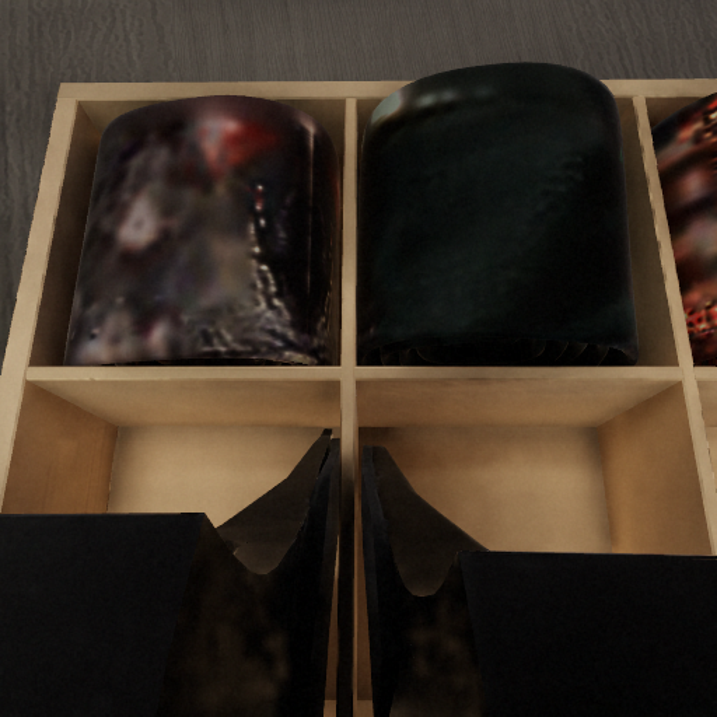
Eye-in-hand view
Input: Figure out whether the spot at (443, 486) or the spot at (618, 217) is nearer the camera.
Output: The spot at (618, 217).
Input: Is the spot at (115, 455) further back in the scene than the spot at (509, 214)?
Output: Yes.
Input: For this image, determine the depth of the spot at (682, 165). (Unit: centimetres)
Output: Approx. 14.2 centimetres.
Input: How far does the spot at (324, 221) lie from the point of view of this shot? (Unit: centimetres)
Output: Approx. 15.2 centimetres.
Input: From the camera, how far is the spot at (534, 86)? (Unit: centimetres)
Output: Approx. 13.8 centimetres.
